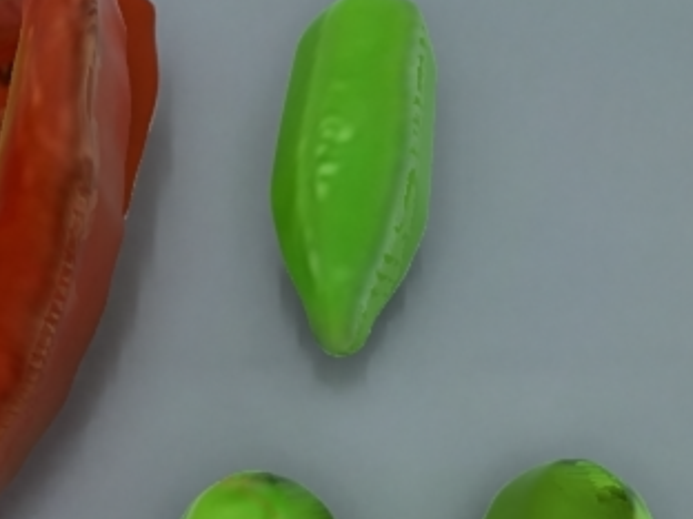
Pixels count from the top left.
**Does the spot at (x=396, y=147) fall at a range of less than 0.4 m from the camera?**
yes

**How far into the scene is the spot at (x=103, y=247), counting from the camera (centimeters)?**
approximately 19.3 cm

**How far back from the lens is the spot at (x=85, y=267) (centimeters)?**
approximately 18.5 cm

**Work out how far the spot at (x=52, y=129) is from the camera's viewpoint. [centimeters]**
approximately 17.0 cm

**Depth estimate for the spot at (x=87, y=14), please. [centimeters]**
approximately 18.1 cm

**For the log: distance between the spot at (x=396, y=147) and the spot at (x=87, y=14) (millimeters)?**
approximately 94 mm

